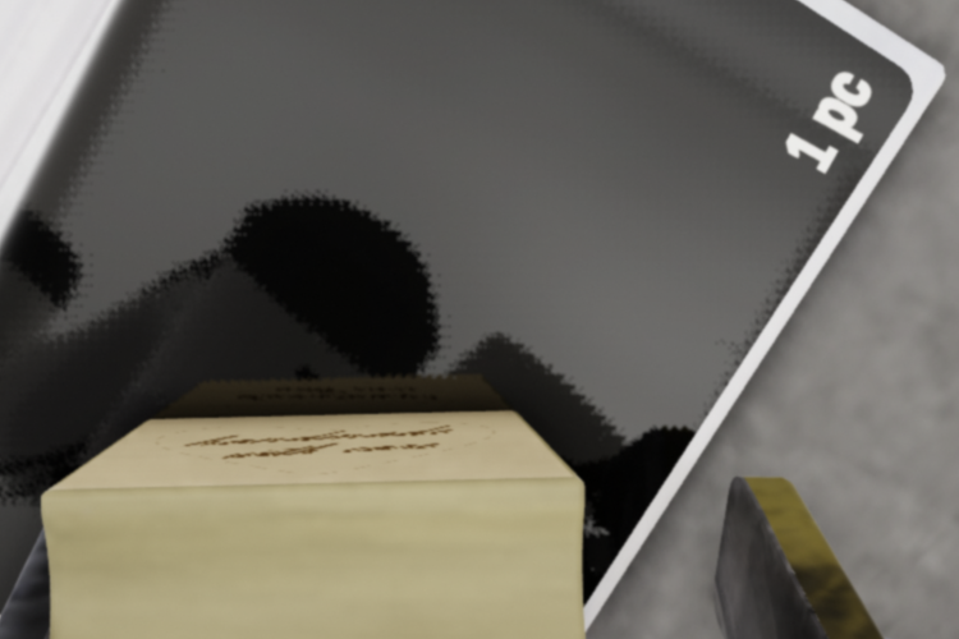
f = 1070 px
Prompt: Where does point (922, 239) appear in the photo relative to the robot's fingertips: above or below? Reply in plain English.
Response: In the photo, point (922, 239) is above the robot's fingertips.

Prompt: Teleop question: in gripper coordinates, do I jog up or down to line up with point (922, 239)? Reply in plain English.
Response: In the gripper frame, pointing straight at point (922, 239) requires the gripper to move up.

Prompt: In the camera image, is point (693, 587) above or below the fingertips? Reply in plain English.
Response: Point (693, 587) appears below the fingertips in the camera image.

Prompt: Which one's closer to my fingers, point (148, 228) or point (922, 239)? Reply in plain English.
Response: For point (148, 228) versus point (922, 239), the item nearer the tool tip is point (148, 228).

